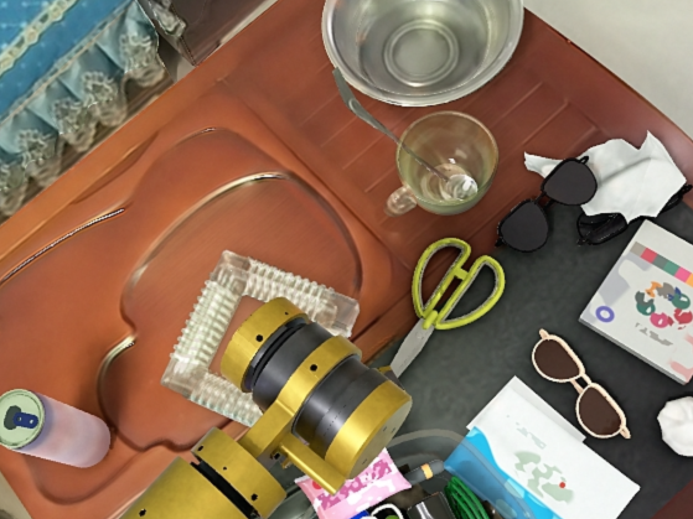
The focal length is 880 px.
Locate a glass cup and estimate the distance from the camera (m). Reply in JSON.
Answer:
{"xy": [440, 131], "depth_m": 0.998}

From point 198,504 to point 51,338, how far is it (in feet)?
1.992

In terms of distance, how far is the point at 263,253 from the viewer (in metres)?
1.023

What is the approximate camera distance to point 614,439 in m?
0.910

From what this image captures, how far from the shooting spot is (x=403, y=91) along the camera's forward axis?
1.054 m

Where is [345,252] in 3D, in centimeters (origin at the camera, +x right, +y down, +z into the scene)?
(-0.2, -0.8, 101.2)

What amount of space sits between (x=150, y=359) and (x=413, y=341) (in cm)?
30.0

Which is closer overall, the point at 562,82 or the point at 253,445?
the point at 253,445

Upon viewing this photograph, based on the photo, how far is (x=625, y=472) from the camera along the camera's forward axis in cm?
89.8

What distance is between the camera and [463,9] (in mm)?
1082

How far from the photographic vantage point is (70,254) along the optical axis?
1048 mm

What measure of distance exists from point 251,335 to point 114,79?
1.151 meters

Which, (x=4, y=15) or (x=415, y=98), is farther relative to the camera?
(x=4, y=15)

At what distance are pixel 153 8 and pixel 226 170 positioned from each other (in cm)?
61.9

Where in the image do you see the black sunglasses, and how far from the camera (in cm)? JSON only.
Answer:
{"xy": [521, 222], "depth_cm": 97.3}

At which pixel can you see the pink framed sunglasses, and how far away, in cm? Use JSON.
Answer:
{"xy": [547, 351], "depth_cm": 93.3}

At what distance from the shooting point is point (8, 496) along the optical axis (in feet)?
3.143

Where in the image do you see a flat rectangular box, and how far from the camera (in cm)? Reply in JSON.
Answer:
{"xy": [673, 301], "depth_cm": 93.4}

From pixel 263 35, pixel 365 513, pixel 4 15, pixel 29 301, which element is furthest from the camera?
pixel 4 15

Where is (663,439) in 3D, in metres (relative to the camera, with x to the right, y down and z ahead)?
(0.315, 0.179, 0.891)

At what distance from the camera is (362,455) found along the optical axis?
50.0 centimetres

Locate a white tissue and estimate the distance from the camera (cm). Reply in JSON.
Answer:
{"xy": [626, 174], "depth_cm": 96.7}
